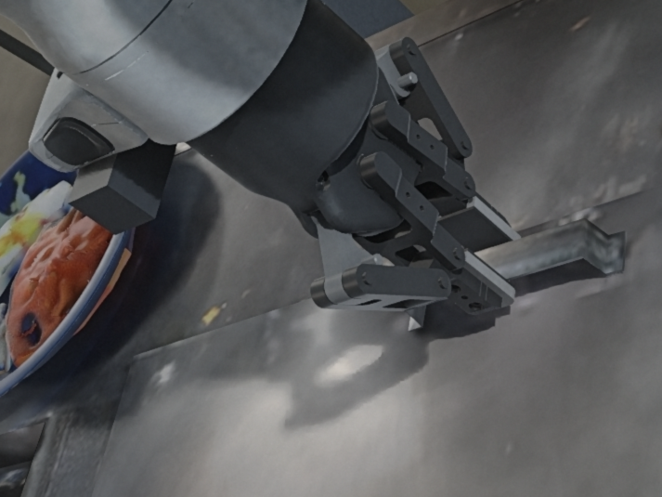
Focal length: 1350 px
camera range to the reddish-orange food @ (25, 311) (millimeters) ... 894
camera range to the point at (275, 329) (millimeters) ... 718
camera range to the point at (271, 214) (millimeters) ... 788
camera range to the point at (174, 38) (millimeters) ... 453
camera range to the point at (159, 137) (millimeters) ... 493
